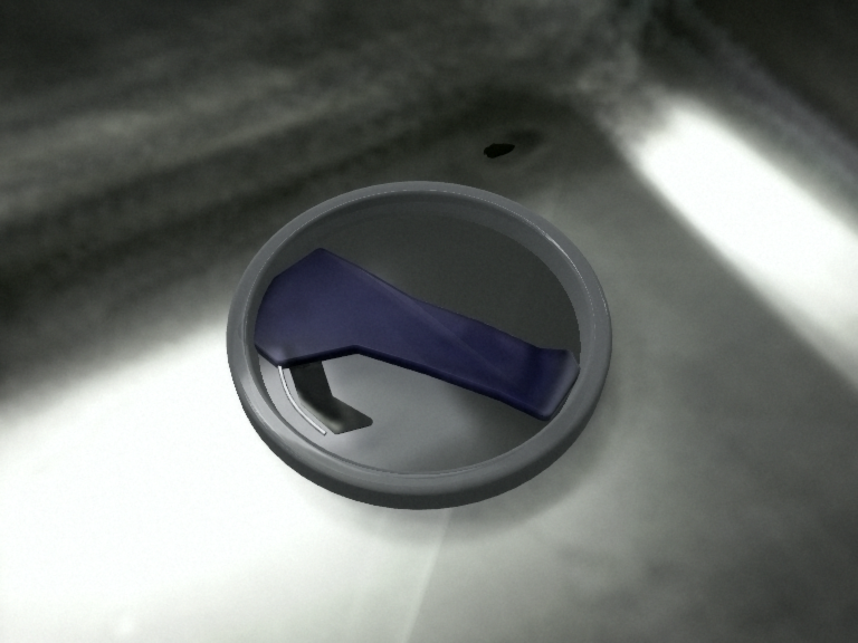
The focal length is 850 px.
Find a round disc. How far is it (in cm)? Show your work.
Position in the image: (409, 368)
Endpoints: (225, 345), (611, 345)
Apparent span = 611 - 225 = 386 px
True span ~ 8.8 cm
Depth = focal length * true span / apparent span = 850 * 8.8 / 386 = 19.4 cm
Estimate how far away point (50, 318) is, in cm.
21.2
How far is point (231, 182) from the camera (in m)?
0.24
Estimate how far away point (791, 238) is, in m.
0.22
